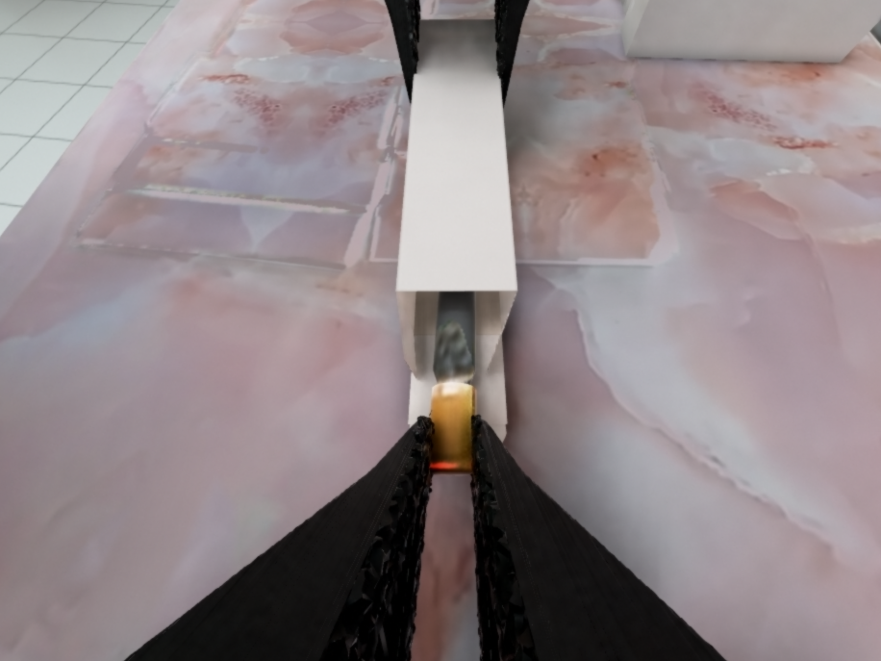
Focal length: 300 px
[request] To line the hand up with the white box seen at (812, 17), how far left or right, and how far up or down in cm?
[reply] Shift it 25.1 cm right and 18.5 cm up.
[request] How far must the jaws travel forward to reach the level of the white box seen at (812, 17) in cm?
[reply] 21.8 cm along the approach axis.
